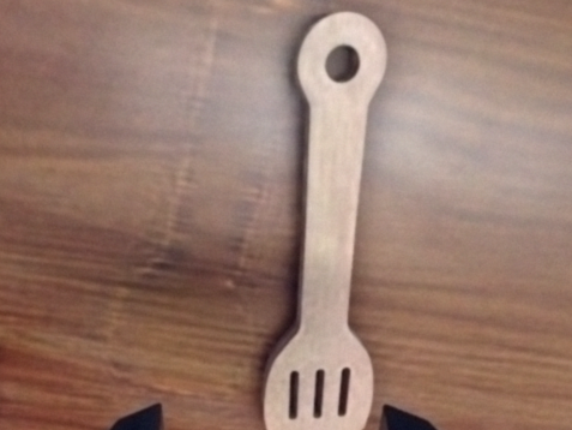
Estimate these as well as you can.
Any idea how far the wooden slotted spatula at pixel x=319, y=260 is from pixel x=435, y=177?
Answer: 4.6cm
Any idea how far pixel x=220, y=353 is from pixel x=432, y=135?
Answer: 10.8cm
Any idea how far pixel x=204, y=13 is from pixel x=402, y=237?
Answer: 9.5cm
